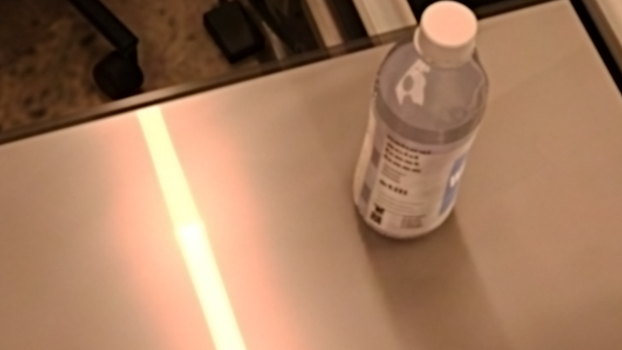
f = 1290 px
The vector from the clear plastic water bottle @ (401, 203) to the spot at (584, 61) has a length of 21.4 centimeters.
The distance from the camera to the spot at (299, 284) is 82.3 centimeters.
The nearer to the camera, of the spot at (191, 98) and the black rectangular box @ (222, 25), is the spot at (191, 98).
From the viewpoint of this photo, the clear plastic water bottle @ (401, 203) is 79.5 centimeters away.
